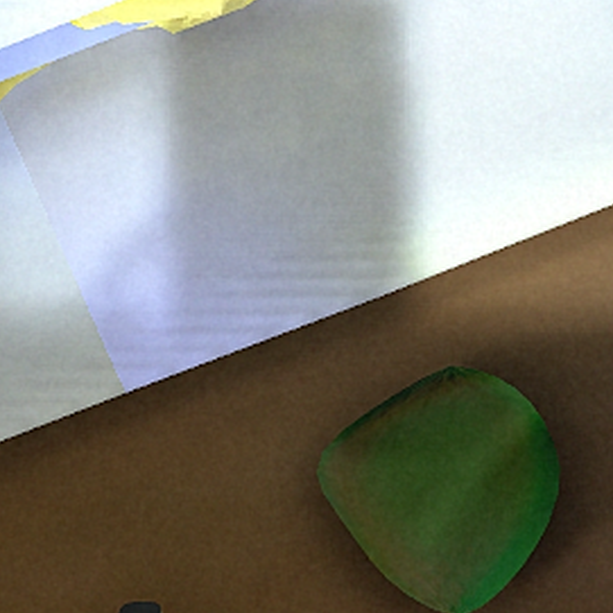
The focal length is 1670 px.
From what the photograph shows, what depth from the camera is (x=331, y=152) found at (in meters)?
0.219

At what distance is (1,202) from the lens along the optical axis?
22.0 centimetres

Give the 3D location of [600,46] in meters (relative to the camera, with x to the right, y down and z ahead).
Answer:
(0.039, -0.035, 0.220)

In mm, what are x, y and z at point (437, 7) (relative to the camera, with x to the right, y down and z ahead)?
(18, -40, 224)

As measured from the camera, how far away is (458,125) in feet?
0.717

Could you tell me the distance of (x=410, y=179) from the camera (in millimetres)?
217

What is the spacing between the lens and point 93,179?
0.220 m

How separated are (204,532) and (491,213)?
54 mm

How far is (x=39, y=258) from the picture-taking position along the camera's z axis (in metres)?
0.217

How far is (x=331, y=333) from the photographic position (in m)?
0.214

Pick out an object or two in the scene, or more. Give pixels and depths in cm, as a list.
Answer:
- loose leaf [444, 449]: 19.9 cm

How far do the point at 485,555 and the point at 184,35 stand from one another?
82mm

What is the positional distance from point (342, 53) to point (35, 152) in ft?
0.139

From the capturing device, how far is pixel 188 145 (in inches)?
8.69

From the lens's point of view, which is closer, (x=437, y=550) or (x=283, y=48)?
(x=437, y=550)
